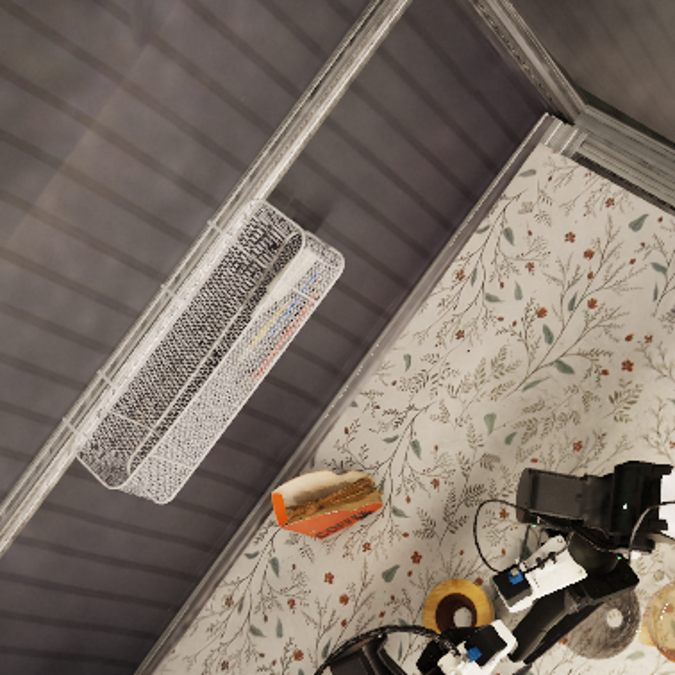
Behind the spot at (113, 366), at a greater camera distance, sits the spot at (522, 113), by 0.3 metres.
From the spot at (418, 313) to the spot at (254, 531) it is 0.4 metres.
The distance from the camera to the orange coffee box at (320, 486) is 1.8 metres.
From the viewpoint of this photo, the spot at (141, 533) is 1.8 metres away.
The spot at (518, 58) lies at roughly 1.7 metres from the camera.
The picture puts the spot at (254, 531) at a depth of 1.9 metres.
